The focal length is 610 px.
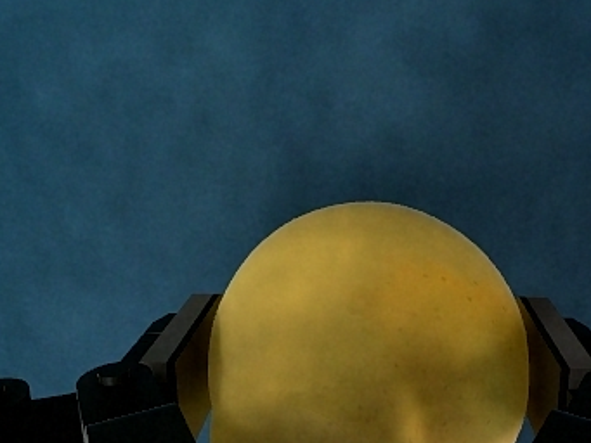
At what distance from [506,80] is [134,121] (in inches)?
5.43

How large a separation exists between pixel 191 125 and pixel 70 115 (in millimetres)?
46

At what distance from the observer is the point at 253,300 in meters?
0.12

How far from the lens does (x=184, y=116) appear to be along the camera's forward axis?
0.759ft

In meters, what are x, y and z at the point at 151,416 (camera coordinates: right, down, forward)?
(-0.019, 0.027, 0.087)

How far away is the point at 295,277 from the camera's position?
0.390 feet

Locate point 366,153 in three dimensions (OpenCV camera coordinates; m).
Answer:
(0.027, -0.026, 0.227)

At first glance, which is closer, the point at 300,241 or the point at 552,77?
the point at 300,241

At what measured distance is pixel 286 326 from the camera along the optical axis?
10.9cm

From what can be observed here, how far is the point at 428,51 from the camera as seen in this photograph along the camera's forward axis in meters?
0.21

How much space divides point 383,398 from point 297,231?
45mm

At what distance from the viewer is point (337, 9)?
21.3 cm

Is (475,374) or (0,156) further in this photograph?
(0,156)

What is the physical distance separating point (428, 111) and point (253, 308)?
12.9cm

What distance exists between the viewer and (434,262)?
0.395ft

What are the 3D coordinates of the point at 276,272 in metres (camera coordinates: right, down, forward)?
(-0.004, 0.010, 0.123)

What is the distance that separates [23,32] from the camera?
229 mm

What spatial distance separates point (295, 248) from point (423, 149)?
0.371ft

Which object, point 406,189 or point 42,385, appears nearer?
point 406,189

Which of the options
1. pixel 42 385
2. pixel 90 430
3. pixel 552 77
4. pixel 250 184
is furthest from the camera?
pixel 42 385

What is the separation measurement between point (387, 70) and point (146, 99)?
89 millimetres

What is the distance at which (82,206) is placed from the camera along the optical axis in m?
0.25

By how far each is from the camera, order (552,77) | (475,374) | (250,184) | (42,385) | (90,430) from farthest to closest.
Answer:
(42,385)
(250,184)
(552,77)
(475,374)
(90,430)
